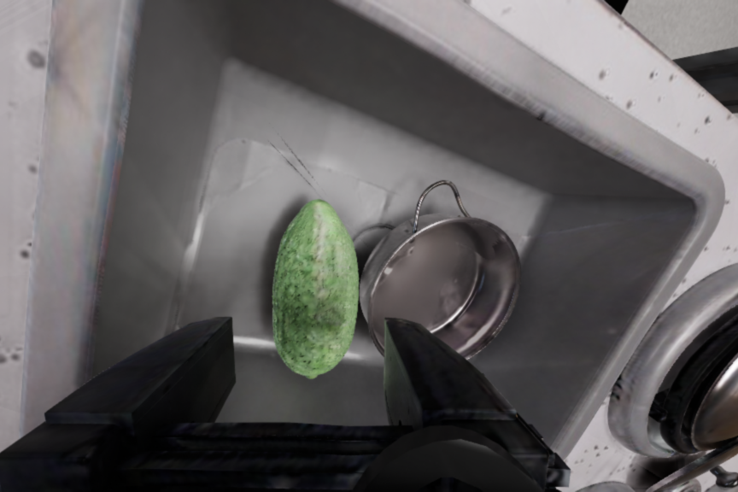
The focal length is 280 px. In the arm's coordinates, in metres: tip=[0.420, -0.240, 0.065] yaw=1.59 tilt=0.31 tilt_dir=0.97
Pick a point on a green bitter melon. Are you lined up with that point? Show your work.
Green bitter melon: pixel (327, 299)
Going straight down, the gripper lands at: (298, 303)
Offset right in the image ≈ 0.012 m
Offset up in the image ≈ 0.002 m
Image right, in the arm's axes = (cos(yaw), sin(yaw)) = (cos(1.59), sin(1.59)) = (-0.019, 1.000)
Image up, in the arm's axes = (-sin(yaw), cos(yaw)) = (-1.000, -0.019)
Move = offset right × image right + offset up × image up = 0.012 × (-0.019, 1.000) + 0.002 × (-1.000, -0.019) = (-0.002, 0.012) m
New position = tip + move = (0.420, -0.240) + (-0.002, 0.012) = (0.418, -0.228) m
Length of the move = √((-0.002)² + 0.012²) = 0.012 m
Lined up (within 0.02 m)? 0.012 < 0.02, so yes
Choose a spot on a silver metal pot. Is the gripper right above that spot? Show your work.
Silver metal pot: pixel (437, 263)
Going straight down, the gripper lands at: (298, 303)
Offset right in the image ≈ 0.092 m
Offset up in the image ≈ -0.006 m (measured in the arm's xy plane; from this camera angle, the point appears above the landing spot)
Image right, in the arm's axes = (cos(yaw), sin(yaw)) = (cos(1.59), sin(1.59)) = (-0.019, 1.000)
Image up, in the arm's axes = (-sin(yaw), cos(yaw)) = (-1.000, -0.019)
Move = offset right × image right + offset up × image up = 0.092 × (-0.019, 1.000) + (-0.006) × (-1.000, -0.019) = (0.004, 0.092) m
New position = tip + move = (0.420, -0.240) + (0.004, 0.092) = (0.424, -0.148) m
Length of the move = √(0.004² + 0.092²) = 0.092 m
Lined up (within 0.02 m)? 0.092 ≥ 0.02, so no
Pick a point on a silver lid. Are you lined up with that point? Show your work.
Silver lid: pixel (730, 448)
Going straight down, the gripper lands at: (298, 303)
Offset right in the image ≈ 0.237 m
Offset up in the image ≈ -0.102 m
Image right, in the arm's axes = (cos(yaw), sin(yaw)) = (cos(1.59), sin(1.59)) = (-0.019, 1.000)
Image up, in the arm's axes = (-sin(yaw), cos(yaw)) = (-1.000, -0.019)
Move = offset right × image right + offset up × image up = 0.237 × (-0.019, 1.000) + (-0.102) × (-1.000, -0.019) = (0.097, 0.239) m
New position = tip + move = (0.420, -0.240) + (0.097, 0.239) = (0.517, -0.001) m
Length of the move = √(0.097² + 0.239²) = 0.258 m
Lined up (within 0.02 m)? 0.258 ≥ 0.02, so no
